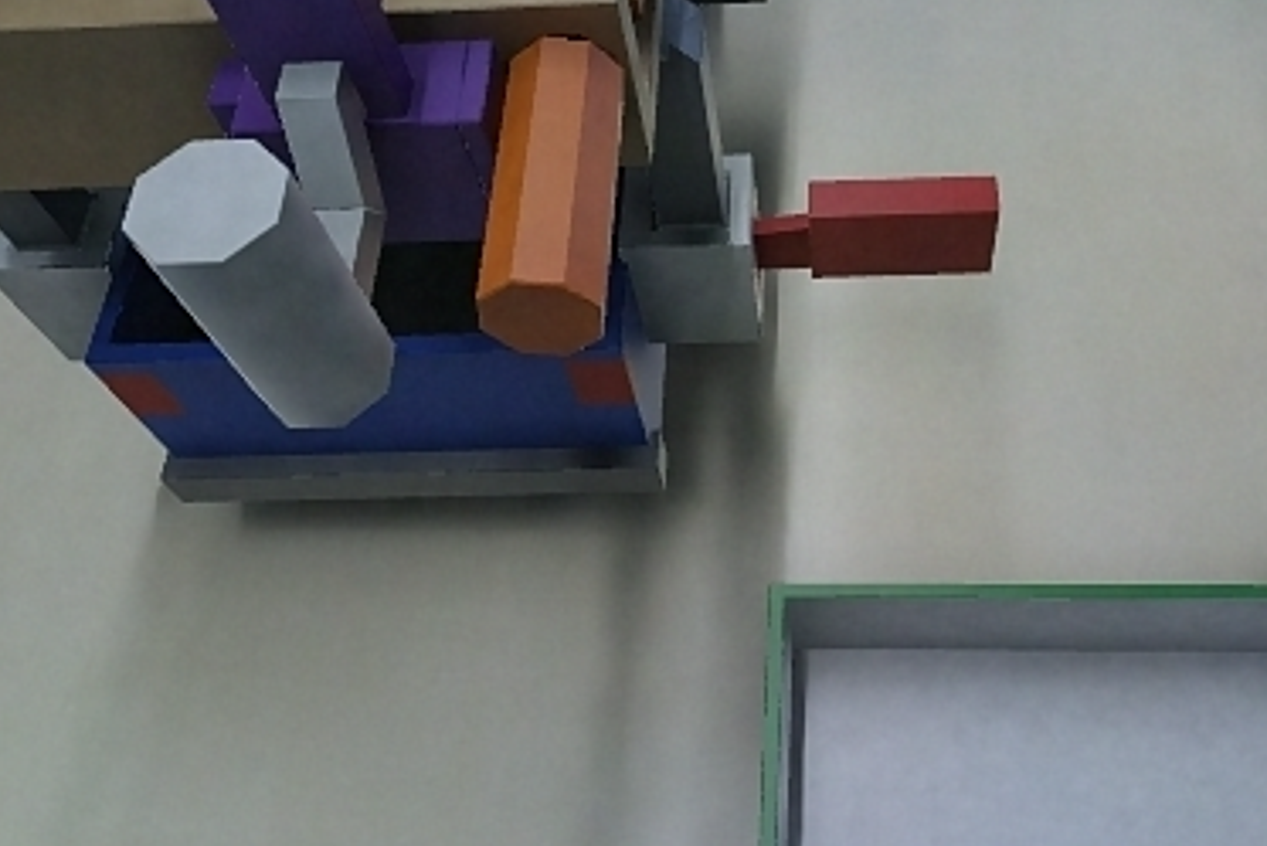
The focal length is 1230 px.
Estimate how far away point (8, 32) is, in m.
0.153
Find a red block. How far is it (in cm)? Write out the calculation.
Location: (830, 239)
Opposite edges: (754, 231), (997, 224)
Span in pixels = √((997 - 754)² + (231 - 224)²) = 243 px
Physical span ≈ 4.6 cm
Distance from the camera = focal length × physical span / span in pixels = 1230 × 4.6 / 243 = 23.3 cm
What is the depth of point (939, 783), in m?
0.237
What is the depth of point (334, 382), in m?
0.133
